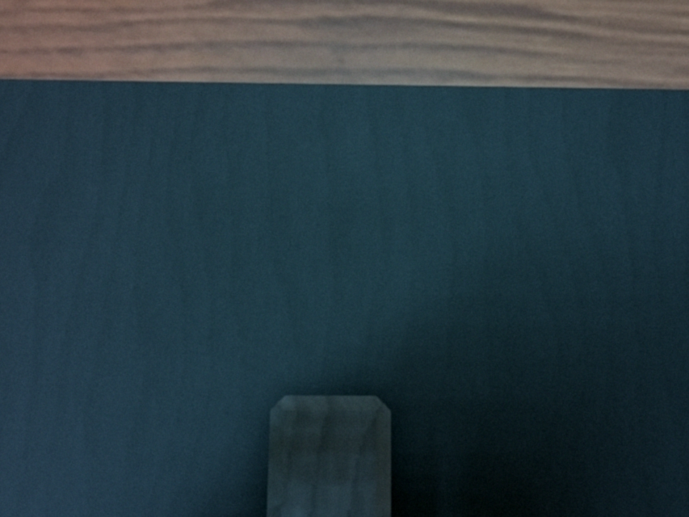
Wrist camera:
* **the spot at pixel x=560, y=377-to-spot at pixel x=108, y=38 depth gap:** 20.9 centimeters
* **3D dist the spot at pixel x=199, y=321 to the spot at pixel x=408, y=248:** 3.0 centimeters
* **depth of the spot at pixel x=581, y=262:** 10.5 centimeters
